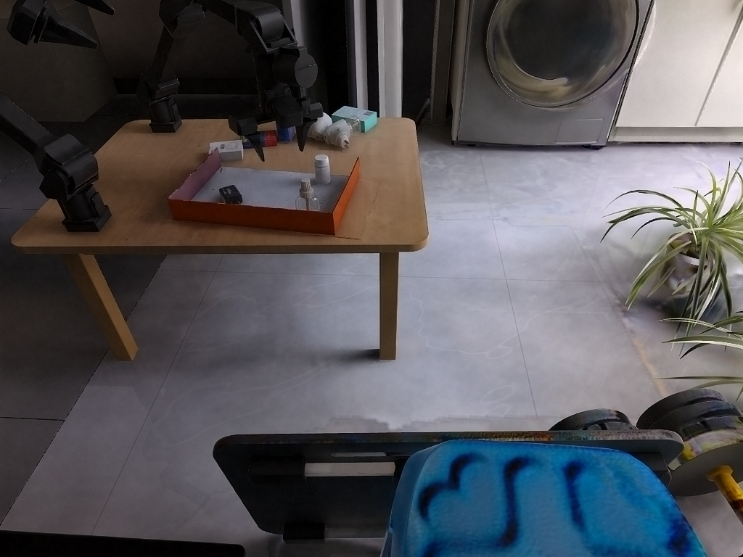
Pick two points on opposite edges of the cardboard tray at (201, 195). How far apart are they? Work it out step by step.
Actual span ≈ 35.4 cm
Edge pixels: (179, 185), (351, 196)
Apparent span = √((351 − 179)² + (196 − 185)²) = 172 px
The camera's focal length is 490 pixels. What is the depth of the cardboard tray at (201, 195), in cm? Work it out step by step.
Depth = focal length × actual span / apparent span = 490 × 35.4 / 172 = 100.8 cm
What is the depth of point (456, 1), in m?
2.048
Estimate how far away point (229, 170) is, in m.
1.127
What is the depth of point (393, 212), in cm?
98.3
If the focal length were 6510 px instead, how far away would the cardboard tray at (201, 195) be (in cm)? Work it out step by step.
Depth = focal length × actual span / apparent span = 6510 × 35.4 / 172 = 1339.8 cm
